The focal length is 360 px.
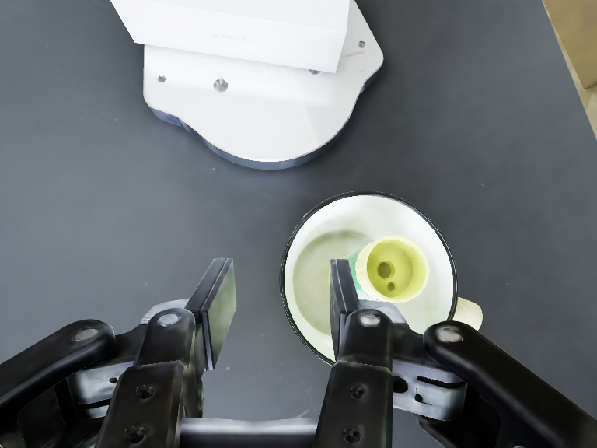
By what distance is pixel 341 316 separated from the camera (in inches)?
4.01

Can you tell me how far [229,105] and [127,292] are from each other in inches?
6.15

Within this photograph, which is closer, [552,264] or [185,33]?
[185,33]

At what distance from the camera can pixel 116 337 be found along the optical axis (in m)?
0.10

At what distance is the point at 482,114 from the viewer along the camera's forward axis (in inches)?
12.13

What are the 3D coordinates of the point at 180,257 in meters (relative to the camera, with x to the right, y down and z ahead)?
(-0.087, 0.025, 0.272)

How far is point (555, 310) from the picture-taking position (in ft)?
0.92

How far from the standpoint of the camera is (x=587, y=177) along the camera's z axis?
30.3cm

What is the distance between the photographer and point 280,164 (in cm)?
27.7

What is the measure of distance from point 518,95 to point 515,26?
6.9 cm

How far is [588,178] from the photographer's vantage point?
0.30m

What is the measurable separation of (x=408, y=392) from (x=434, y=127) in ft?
0.86

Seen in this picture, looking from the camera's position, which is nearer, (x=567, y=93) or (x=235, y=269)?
(x=235, y=269)

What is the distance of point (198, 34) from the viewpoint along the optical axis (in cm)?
25.9

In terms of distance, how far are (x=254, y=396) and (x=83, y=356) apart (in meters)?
0.20

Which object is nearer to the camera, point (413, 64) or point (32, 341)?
point (32, 341)

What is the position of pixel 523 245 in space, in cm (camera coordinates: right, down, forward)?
(18.2, 1.7, 28.9)
